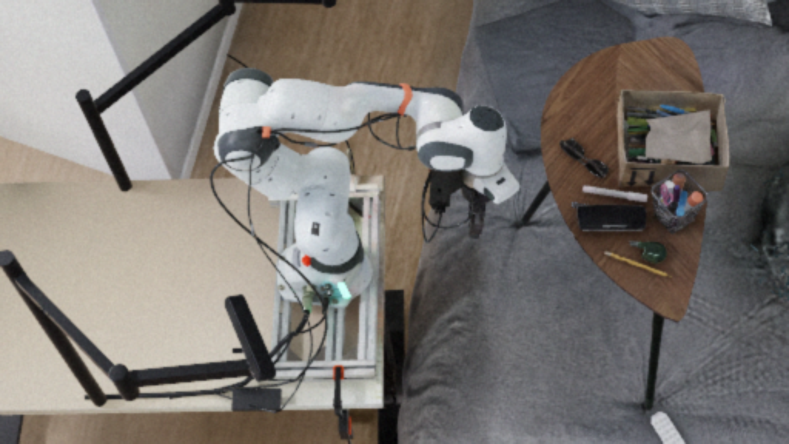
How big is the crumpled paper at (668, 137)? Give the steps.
Physical size ~ 14.5 cm
Edge pixels: (645, 138), (710, 136)
Apparent size = sqrt((710 - 645)**2 + (138 - 136)**2) = 65 px
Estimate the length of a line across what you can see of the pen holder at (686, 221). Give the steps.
Physical size ~ 12.5 cm
Edge pixels: (656, 218), (697, 182)
Apparent size = sqrt((697 - 656)**2 + (218 - 182)**2) = 55 px
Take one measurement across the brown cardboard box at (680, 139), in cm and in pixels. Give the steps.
Physical size ~ 25.0 cm
Edge pixels: (618, 138), (728, 141)
Apparent size = sqrt((728 - 618)**2 + (141 - 138)**2) = 110 px
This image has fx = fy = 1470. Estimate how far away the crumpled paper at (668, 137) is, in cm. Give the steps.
Depth = focal length * physical size / apparent size = 1470 * 14.5 / 65 = 327.9 cm
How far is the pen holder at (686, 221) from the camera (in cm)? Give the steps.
Depth = focal length * physical size / apparent size = 1470 * 12.5 / 55 = 334.1 cm
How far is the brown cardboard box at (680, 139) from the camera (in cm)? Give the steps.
Depth = focal length * physical size / apparent size = 1470 * 25.0 / 110 = 334.1 cm
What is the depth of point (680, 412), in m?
3.569
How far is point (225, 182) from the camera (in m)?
3.666
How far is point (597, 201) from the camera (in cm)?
334.0
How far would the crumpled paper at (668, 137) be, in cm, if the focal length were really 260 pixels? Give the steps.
Depth = focal length * physical size / apparent size = 260 * 14.5 / 65 = 58.0 cm
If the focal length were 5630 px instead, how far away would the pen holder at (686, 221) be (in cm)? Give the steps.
Depth = focal length * physical size / apparent size = 5630 * 12.5 / 55 = 1279.5 cm
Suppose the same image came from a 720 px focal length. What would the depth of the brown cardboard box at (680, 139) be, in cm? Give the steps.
Depth = focal length * physical size / apparent size = 720 * 25.0 / 110 = 163.6 cm
